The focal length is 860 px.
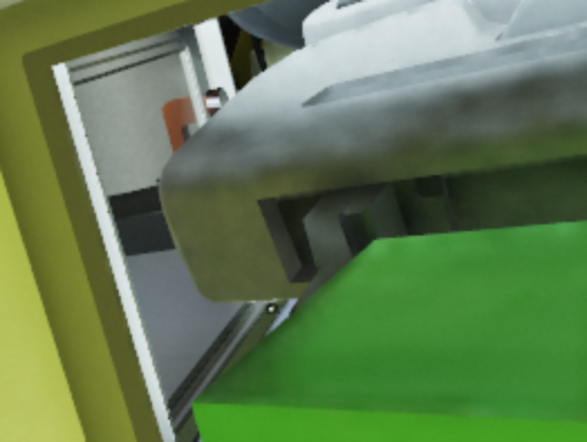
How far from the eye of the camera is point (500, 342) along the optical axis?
0.105 meters

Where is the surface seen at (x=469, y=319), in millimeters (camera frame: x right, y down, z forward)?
(21, 12, 114)

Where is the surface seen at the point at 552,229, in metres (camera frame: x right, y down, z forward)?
(0.038, 0.001, 0.140)

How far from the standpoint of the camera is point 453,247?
14.3 cm

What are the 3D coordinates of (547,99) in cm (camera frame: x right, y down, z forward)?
(4.6, -2.2, 17.2)

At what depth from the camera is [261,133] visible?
0.711ft

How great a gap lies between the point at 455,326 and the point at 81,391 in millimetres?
127

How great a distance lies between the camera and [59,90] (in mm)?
186

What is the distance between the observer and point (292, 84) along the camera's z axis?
9.43 inches

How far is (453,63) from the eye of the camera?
22.3 cm

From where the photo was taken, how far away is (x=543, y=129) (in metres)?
0.165

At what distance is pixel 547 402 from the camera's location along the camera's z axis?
9.0 centimetres

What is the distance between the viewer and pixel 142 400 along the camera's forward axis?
0.664 ft
